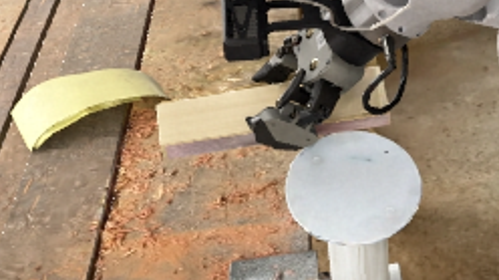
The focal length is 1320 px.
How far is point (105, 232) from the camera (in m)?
1.54
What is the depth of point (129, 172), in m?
1.68
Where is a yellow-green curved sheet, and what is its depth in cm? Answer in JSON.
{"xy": [73, 103], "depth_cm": 178.8}
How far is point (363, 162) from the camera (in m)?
1.26
